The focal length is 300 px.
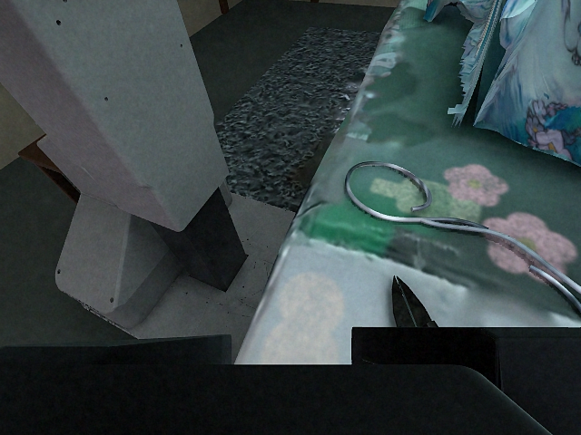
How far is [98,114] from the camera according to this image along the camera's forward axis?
332 mm

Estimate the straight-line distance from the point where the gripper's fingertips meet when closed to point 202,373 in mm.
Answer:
82

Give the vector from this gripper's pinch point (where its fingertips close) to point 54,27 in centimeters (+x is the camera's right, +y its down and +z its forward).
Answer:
(-21.5, -22.2, 16.0)

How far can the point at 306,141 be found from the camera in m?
1.520

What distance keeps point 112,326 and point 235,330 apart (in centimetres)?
56.2

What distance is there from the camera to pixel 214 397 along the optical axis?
3.3cm

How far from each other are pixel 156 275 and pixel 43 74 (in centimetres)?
53.2

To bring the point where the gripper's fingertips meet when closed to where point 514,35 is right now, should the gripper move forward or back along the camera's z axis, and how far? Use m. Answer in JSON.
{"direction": "forward", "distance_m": 0.096}

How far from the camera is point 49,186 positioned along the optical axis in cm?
147.5

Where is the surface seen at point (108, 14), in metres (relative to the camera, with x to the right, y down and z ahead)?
(-0.189, -0.212, 0.310)

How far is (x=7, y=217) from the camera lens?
4.493ft

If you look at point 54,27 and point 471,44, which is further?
point 471,44

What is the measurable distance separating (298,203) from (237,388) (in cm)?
124.4

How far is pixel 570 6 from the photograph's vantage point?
0.187 metres

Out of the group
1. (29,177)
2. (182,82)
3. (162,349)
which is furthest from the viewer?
(29,177)

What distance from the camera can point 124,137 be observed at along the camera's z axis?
14.51 inches

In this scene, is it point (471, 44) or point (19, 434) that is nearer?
point (19, 434)

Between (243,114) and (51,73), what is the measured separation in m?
1.485

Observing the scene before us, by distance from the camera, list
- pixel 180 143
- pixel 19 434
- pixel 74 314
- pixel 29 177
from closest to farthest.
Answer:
pixel 19 434
pixel 180 143
pixel 74 314
pixel 29 177

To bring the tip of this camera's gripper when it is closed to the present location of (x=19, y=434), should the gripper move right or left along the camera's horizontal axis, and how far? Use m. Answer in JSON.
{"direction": "left", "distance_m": 0.027}

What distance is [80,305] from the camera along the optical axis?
1068 millimetres

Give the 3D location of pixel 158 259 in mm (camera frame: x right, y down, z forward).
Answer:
(-326, 104, 737)

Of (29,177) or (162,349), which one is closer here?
(162,349)

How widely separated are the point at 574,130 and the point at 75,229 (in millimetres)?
888

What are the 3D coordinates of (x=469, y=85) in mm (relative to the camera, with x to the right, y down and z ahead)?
(163, -120, 272)

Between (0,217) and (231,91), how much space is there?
1.344 meters

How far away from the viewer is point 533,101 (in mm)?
231
